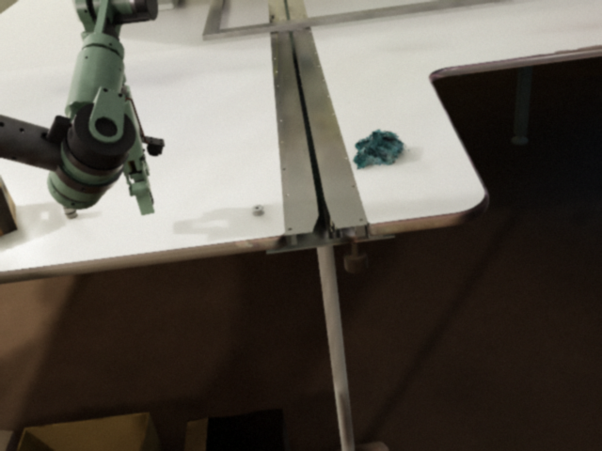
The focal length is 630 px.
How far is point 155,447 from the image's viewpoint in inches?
66.07

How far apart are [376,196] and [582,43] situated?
3.009 feet

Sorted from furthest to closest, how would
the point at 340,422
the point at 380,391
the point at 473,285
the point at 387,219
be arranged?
the point at 473,285, the point at 380,391, the point at 340,422, the point at 387,219

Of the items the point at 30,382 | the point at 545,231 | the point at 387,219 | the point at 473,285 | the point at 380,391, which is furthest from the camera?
the point at 545,231

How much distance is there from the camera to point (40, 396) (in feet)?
6.588

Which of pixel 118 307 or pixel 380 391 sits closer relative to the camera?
pixel 380 391

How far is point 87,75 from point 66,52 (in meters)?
1.536

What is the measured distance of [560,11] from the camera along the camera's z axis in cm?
191.4

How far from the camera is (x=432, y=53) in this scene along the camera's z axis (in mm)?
1732

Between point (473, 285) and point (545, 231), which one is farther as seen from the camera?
point (545, 231)

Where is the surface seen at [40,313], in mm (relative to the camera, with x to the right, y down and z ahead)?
(-982, 332, 2372)

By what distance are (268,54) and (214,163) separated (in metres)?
0.700

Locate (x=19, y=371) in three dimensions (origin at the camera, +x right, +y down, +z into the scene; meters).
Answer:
(-0.948, 0.492, 2.116)

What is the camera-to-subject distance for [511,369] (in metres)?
1.876

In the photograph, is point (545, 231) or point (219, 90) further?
point (545, 231)

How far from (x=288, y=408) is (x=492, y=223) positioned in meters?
1.189

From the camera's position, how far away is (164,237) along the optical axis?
1089 mm

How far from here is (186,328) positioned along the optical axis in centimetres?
220.3

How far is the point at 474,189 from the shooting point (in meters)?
1.104

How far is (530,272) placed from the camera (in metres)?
2.245

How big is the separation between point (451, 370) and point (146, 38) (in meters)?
1.511

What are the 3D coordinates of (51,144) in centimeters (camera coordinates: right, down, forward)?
(-26.9, -8.8, 67.7)

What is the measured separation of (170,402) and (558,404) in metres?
1.129
